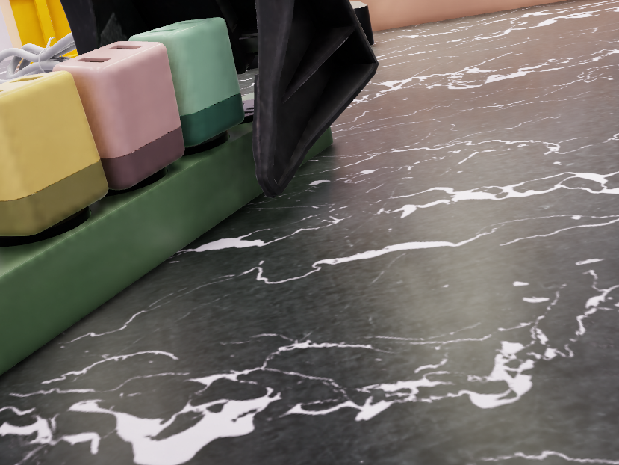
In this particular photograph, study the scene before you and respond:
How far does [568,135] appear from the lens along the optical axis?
1.270 feet

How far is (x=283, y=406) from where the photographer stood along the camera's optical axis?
0.220 meters

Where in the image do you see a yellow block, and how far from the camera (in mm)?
(28, 187), 271 mm

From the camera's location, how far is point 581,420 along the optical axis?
0.636 ft

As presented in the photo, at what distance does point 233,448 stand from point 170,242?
0.442ft

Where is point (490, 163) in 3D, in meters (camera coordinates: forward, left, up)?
(0.370, -0.077, 0.029)

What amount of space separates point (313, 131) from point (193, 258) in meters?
0.076

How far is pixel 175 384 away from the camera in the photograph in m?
0.239

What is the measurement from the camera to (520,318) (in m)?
0.242

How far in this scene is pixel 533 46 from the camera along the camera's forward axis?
0.578 m

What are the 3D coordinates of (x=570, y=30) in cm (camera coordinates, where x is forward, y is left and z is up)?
(60.9, -18.2, 14.1)

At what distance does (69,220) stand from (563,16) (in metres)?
0.488

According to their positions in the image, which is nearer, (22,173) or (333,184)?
(22,173)

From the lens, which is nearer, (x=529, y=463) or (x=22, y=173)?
(x=529, y=463)

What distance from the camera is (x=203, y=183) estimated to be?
0.345m

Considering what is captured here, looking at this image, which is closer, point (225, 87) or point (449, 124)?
point (225, 87)

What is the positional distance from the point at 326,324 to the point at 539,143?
0.171 m

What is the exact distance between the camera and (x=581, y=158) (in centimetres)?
35.7
